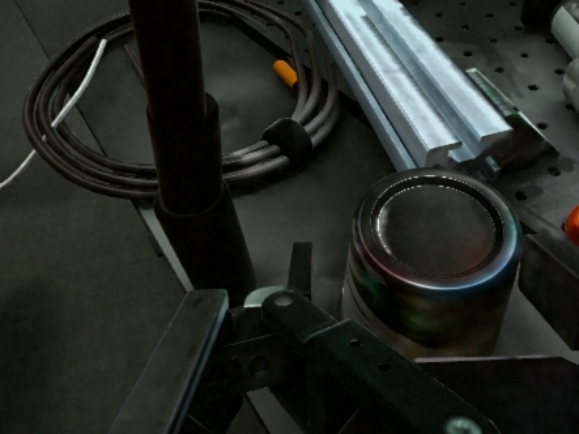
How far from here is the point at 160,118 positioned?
12.8 cm

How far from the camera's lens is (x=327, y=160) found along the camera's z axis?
0.846ft

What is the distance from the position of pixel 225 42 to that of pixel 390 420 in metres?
0.337

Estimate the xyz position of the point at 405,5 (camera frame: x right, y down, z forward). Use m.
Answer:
(0.090, -0.163, 0.340)

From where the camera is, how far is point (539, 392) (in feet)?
0.269

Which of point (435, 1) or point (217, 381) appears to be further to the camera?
point (435, 1)

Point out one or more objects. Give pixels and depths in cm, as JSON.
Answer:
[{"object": "white cord", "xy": [17, 171], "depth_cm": 29.0}]

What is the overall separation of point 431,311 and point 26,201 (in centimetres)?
151.1

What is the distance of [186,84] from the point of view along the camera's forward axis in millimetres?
120

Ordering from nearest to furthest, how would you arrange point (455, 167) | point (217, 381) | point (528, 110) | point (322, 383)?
point (322, 383) → point (217, 381) → point (455, 167) → point (528, 110)

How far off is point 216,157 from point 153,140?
2.0 cm

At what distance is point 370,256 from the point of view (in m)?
0.136

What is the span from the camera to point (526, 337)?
0.178 meters

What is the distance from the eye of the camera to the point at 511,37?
0.297 meters

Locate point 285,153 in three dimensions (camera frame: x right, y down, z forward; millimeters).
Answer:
(-2, -34, 244)

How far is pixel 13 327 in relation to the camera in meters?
1.124

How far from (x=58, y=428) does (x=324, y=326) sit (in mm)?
1060

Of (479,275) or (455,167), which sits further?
(455,167)
